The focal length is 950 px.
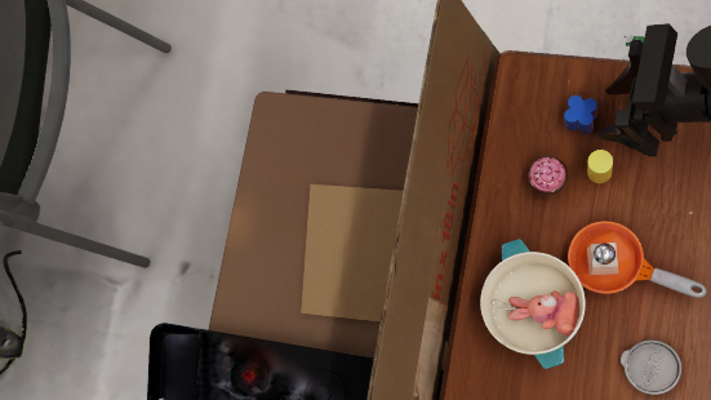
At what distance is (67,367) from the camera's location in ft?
7.12

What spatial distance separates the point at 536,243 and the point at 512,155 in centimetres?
12.1

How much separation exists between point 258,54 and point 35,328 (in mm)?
830

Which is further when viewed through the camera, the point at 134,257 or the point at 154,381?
the point at 134,257

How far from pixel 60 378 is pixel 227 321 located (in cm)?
90.4

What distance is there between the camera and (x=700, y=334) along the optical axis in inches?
46.06

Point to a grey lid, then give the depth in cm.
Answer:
(650, 356), 117.6 cm

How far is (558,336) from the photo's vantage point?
3.951ft

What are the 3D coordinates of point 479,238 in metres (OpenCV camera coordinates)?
(0.162, 0.050, 1.256)

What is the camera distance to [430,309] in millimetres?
1238

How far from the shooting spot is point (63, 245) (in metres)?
2.24

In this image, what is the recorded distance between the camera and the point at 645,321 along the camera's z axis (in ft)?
3.90

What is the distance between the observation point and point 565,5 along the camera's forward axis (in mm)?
2075

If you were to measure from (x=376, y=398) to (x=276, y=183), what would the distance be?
47.3 cm

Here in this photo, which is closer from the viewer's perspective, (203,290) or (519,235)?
(519,235)

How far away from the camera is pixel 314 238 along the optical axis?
1436 mm

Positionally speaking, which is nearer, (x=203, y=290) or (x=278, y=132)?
(x=278, y=132)

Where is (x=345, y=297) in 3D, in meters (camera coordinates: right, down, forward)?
(-0.016, 0.144, 1.406)

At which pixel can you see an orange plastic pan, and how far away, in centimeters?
(626, 240), 120.7 centimeters
